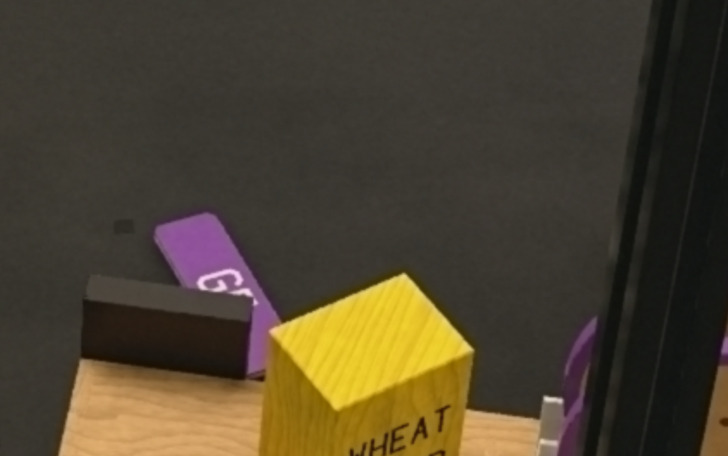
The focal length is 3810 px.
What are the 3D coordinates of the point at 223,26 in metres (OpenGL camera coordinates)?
(-0.057, 0.082, -1.555)

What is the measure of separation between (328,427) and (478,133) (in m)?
0.40

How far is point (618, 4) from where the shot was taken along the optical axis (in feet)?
5.20

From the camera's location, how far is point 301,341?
3.764 feet

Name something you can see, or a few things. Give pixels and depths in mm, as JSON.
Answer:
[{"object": "flour", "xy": [325, 441], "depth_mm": 1143}]

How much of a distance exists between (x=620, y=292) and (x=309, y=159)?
75.9 centimetres

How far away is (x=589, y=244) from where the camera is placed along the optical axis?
1481 mm

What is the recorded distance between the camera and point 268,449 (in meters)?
1.18

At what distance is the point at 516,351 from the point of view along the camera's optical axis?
4.715 feet

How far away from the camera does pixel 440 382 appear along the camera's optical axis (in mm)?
1151

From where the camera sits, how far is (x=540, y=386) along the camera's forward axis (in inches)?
56.12

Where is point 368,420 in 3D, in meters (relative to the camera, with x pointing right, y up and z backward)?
(0.001, -0.058, -1.141)

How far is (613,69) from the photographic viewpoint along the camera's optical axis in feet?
5.10

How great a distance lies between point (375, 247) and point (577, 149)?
10.2cm
